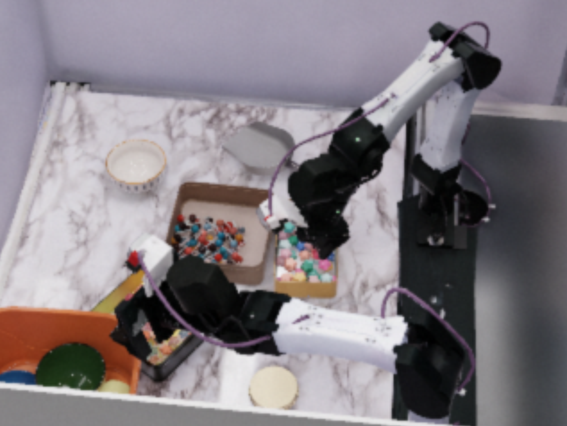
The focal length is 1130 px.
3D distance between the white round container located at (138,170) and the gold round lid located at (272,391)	56 cm
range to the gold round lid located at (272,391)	192 cm
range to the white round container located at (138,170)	223 cm
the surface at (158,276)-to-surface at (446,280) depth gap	47 cm
